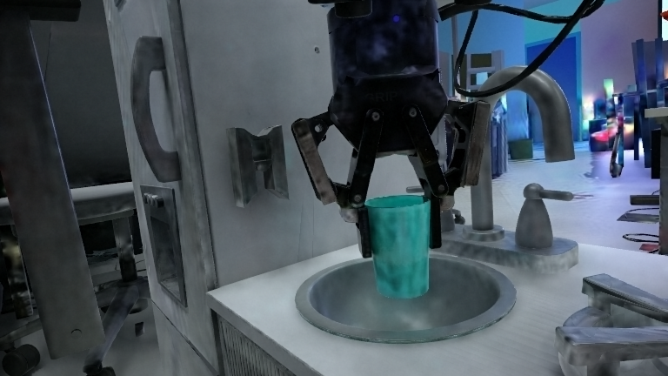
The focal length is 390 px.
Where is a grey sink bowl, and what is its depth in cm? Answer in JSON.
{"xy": [350, 307], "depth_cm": 36.0}
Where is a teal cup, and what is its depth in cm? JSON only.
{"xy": [398, 238], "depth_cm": 27.2}
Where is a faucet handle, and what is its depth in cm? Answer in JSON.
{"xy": [535, 230], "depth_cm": 32.9}
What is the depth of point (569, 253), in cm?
31.9
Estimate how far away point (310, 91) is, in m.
0.400
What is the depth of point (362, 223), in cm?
27.8
